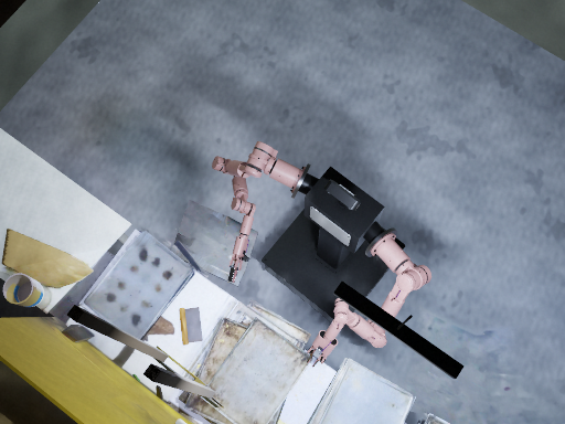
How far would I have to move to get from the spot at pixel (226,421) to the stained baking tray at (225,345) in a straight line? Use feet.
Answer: 1.1
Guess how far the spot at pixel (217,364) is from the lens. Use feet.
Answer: 10.4
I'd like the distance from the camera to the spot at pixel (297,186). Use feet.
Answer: 10.0
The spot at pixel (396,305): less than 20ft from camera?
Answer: Yes
